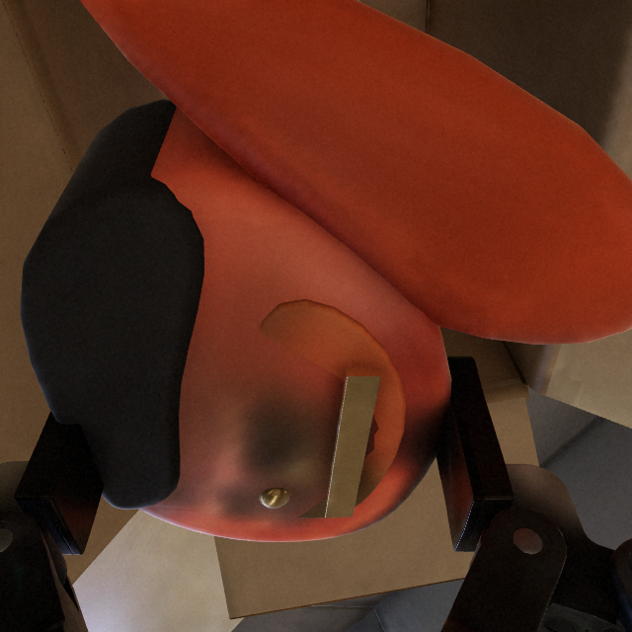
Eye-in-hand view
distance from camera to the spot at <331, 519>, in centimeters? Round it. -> 15 cm.
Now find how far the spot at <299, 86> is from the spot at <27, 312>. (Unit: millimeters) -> 57 mm.
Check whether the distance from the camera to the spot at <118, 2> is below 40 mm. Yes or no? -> No.
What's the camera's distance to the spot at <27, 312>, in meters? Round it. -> 0.10 m.
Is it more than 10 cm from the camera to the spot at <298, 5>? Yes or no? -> No.
